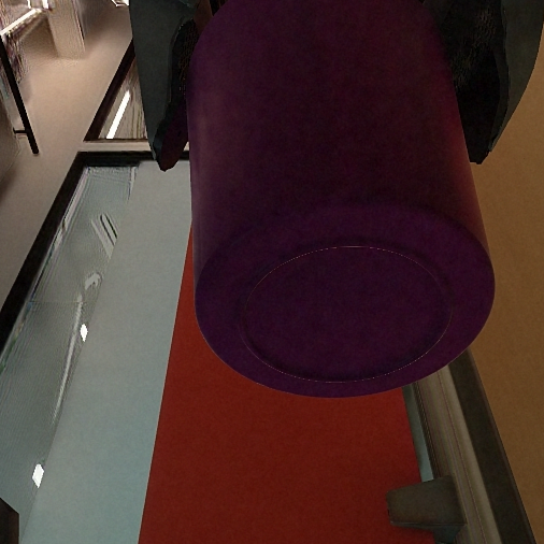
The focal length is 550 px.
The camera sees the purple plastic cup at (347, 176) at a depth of eight centimetres.
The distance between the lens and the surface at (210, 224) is nine centimetres.
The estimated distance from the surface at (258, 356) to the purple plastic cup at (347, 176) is four centimetres.
